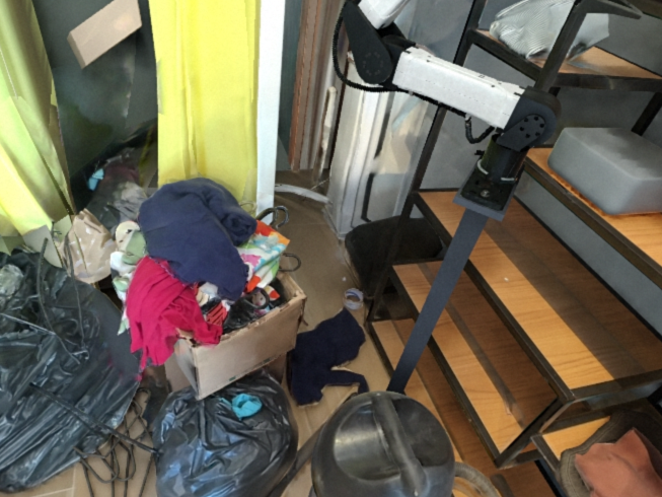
[INFO] camera range gap the point at (463,450) over the grey block at (626,175): 0.61 m
[INFO] the point at (250,337) depth value: 0.99 m
[INFO] d(the point at (52,476), the point at (295,211)): 1.49 m
[INFO] depth at the vacuum cleaner at (373,475): 0.80 m
[INFO] Euclidean distance the vacuum cleaner at (373,475) to the grey block at (626,175): 0.68 m
[INFO] the point at (52,476) or the point at (559,194) farther away: the point at (52,476)
[INFO] the point at (559,194) to the point at (463,450) straight line: 0.90 m
[INFO] camera depth of the point at (270,335): 1.05 m
